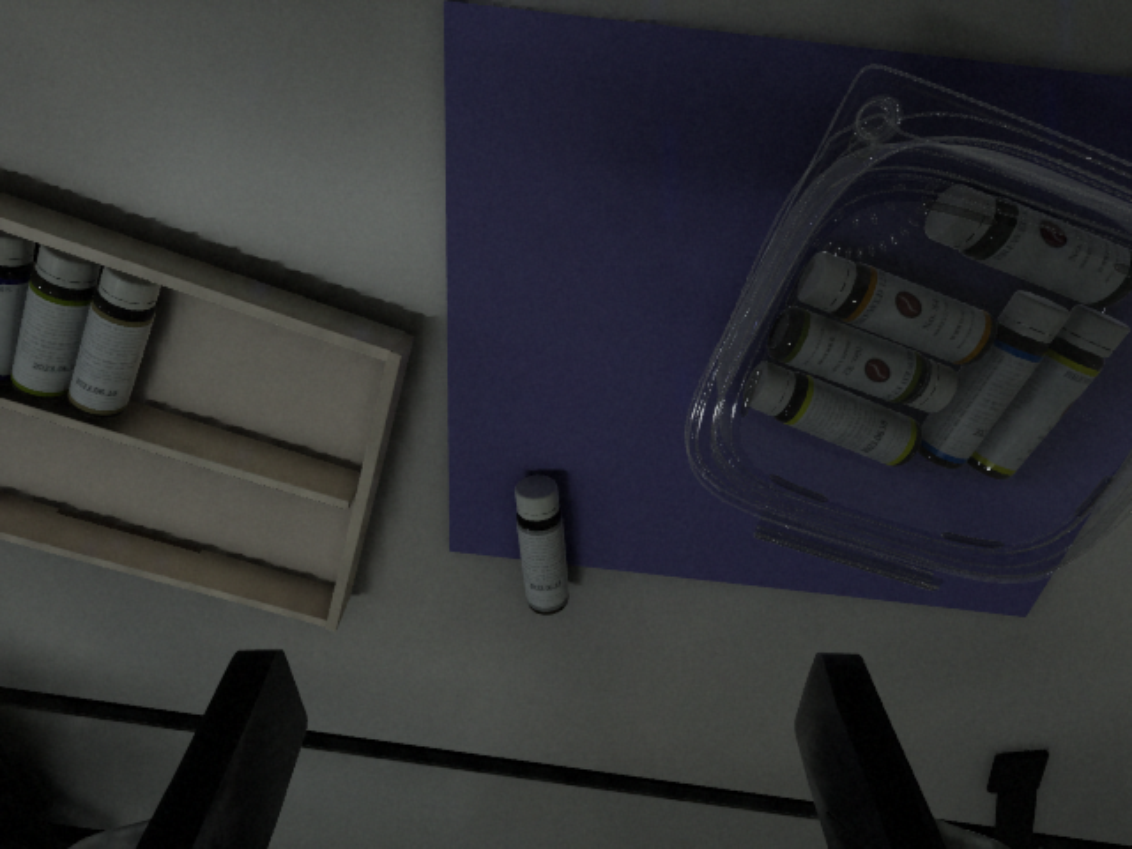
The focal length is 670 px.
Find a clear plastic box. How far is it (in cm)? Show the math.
Pixel: (874, 444)
Endpoints: (865, 571), (1044, 127)
Size in the image = √((1044 - 865)² + (571 - 127)²) = 479 px
Physical size ≈ 17.2 cm
Depth = focal length · physical size / size in the image = 670 · 17.2 / 479 = 24.1 cm
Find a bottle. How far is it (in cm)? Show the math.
Pixel: (545, 533)
Endpoints: (521, 564), (565, 559)
Size in the image = √((565 - 521)² + (564 - 559)²) = 44 px
Physical size ≈ 2.3 cm
Depth = focal length · physical size / size in the image = 670 · 2.3 / 44 = 35.0 cm
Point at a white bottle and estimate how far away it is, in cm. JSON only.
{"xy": [101, 377], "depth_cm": 30.1}
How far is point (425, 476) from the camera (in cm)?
35.1
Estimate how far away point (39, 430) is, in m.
0.35
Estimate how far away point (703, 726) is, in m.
0.44
